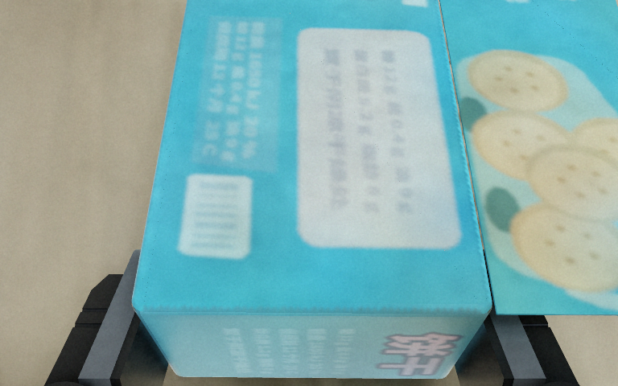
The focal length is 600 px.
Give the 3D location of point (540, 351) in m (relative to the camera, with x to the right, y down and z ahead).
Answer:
(0.040, 0.028, 0.104)

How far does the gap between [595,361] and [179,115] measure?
0.12 meters

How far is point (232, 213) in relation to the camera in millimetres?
107

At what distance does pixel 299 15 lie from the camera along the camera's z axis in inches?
5.33

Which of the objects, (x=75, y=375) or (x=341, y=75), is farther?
(x=341, y=75)

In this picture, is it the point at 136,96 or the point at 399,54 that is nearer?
the point at 399,54

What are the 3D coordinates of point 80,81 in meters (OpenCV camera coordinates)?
(-0.081, -0.040, 0.212)

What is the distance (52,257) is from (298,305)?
0.11m

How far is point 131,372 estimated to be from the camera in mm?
99

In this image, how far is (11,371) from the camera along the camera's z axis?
157mm

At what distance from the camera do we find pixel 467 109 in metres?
0.12

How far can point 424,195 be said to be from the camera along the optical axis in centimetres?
10.9

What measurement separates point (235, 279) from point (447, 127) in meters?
0.05

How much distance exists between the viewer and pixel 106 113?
0.670 ft

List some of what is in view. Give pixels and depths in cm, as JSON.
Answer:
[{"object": "blue food package", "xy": [294, 135], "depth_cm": 11.7}]

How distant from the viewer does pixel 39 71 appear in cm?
21.5

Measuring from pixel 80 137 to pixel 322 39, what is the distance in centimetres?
10.5

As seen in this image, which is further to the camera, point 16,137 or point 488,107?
point 16,137
